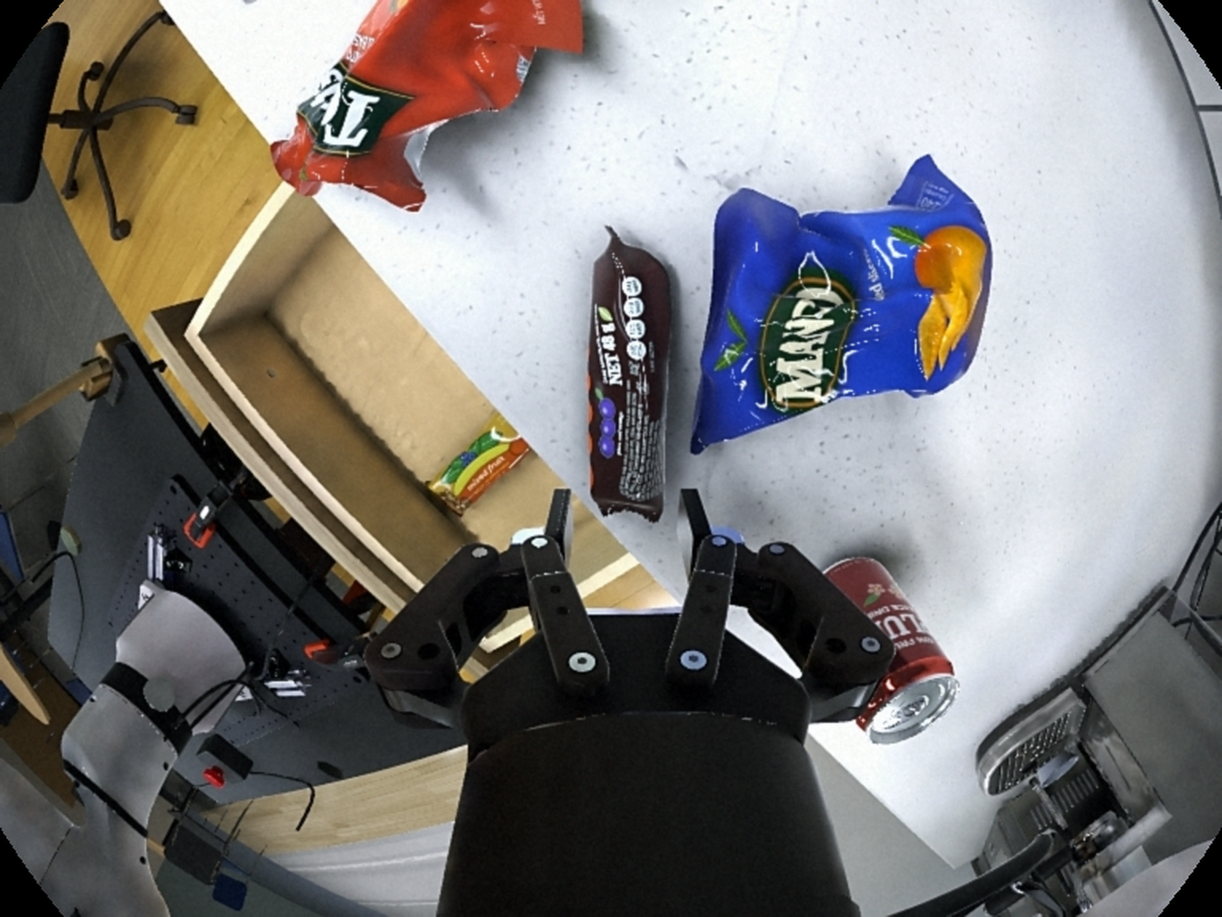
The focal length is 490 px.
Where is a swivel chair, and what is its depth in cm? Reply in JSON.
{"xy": [185, 120], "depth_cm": 72.2}
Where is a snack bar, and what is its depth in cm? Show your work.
Location: (465, 481)
Opposite edges: (463, 450), (494, 483)
Apparent size = sqrt((494 - 463)**2 + (483 - 450)**2) = 45 px
Actual size ~ 3.8 cm
Distance from the camera = focal length * actual size / apparent size = 490 * 3.8 / 45 = 41.4 cm
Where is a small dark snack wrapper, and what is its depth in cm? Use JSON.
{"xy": [637, 293], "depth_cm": 18.5}
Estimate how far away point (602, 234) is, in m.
0.202
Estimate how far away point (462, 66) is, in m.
0.135
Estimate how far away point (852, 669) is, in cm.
10.5
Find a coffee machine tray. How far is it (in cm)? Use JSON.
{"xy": [1009, 736], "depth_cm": 35.4}
